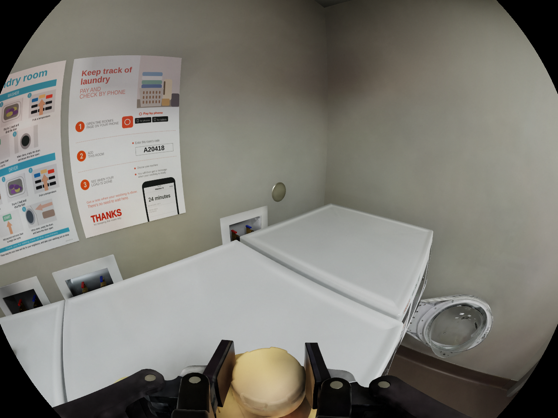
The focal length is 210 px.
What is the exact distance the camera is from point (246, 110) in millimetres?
834

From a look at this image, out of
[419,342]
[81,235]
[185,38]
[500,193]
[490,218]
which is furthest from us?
[419,342]

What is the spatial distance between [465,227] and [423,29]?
1.14 metres

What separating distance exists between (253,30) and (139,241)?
1034mm

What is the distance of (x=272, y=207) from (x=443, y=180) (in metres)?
0.95

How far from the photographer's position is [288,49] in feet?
2.93

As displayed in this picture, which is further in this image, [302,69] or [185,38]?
[302,69]

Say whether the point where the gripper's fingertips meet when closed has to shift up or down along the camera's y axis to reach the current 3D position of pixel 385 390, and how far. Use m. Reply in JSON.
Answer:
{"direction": "up", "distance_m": 0.020}

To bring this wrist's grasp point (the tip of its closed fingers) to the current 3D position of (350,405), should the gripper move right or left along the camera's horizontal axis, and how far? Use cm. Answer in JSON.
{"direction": "right", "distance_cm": 3.1}

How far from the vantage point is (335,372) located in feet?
0.24

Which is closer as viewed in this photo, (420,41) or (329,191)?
(420,41)

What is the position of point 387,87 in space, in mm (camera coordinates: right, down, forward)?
(623, -696, 937)

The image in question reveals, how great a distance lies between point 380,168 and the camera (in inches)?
43.73

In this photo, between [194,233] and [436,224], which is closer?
[194,233]

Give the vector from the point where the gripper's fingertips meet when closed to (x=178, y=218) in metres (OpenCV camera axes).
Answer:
(-0.381, -0.049, 0.633)

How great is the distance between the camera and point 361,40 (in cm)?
92.8

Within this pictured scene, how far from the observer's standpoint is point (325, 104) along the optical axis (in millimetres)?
1221

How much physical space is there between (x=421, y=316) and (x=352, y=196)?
0.89 meters

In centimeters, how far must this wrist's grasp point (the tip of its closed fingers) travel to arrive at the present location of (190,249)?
78.9

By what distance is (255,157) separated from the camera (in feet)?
3.07

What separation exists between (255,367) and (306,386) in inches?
1.12

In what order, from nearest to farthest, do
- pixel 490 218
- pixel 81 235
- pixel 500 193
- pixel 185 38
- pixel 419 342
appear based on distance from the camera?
pixel 81 235 → pixel 185 38 → pixel 500 193 → pixel 490 218 → pixel 419 342

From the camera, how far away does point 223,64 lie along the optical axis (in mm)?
690

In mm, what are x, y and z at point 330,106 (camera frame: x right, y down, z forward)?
(340, -676, 1227)

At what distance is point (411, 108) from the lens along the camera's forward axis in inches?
34.81

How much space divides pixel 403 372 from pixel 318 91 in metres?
2.11

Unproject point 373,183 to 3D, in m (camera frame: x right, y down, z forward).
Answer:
(0.571, -0.152, 1.165)
